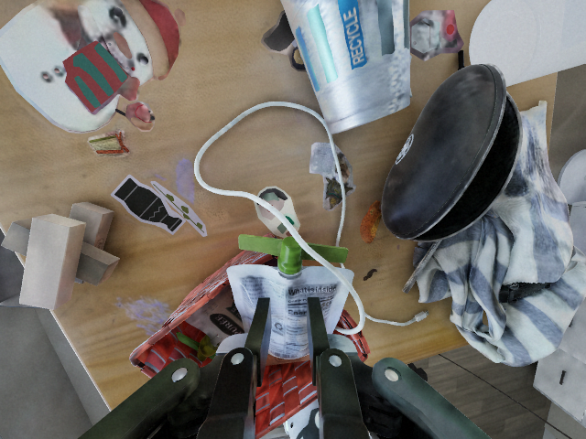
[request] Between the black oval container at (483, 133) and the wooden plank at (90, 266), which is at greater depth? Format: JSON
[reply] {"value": "wooden plank"}
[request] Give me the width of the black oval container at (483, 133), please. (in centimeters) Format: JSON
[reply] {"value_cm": 9.8}
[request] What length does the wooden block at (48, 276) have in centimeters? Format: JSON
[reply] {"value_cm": 7.7}
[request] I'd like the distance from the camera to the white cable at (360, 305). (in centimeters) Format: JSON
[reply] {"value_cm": 13.2}
